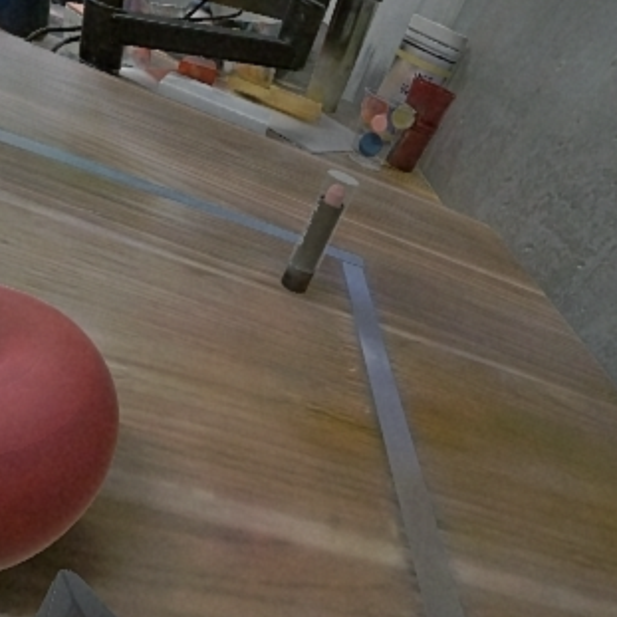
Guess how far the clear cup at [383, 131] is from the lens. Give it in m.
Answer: 0.828 meters
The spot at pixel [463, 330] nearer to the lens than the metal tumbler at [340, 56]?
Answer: yes
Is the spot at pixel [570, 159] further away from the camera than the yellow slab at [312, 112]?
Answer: no
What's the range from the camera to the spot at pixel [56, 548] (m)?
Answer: 0.133 meters
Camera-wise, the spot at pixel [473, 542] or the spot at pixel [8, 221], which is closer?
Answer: the spot at pixel [473, 542]
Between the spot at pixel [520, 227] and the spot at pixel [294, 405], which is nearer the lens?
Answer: the spot at pixel [294, 405]
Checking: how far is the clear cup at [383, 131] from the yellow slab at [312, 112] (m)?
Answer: 0.213 meters
